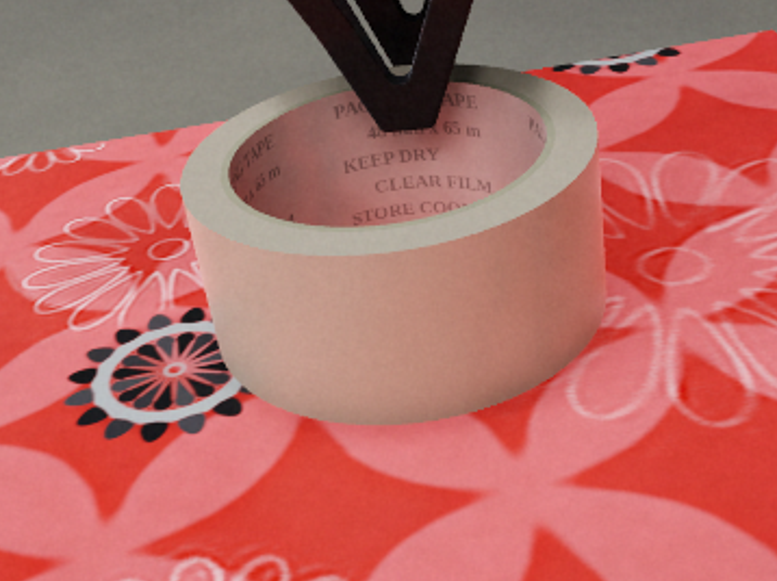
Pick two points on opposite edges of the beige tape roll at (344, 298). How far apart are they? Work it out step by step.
Real size ≈ 9.3 cm
Edges: (200, 269), (602, 225)
Apparent size = √((602 − 200)² + (269 − 225)²) = 404 px
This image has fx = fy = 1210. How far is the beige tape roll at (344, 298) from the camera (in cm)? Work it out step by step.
Distance from the camera = focal length × real size / apparent size = 1210 × 9.3 / 404 = 27.9 cm
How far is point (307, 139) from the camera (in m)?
0.327
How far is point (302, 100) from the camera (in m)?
0.325
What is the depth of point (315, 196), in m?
0.336
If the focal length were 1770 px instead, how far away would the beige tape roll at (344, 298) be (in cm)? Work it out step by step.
Distance from the camera = focal length × real size / apparent size = 1770 × 9.3 / 404 = 40.7 cm
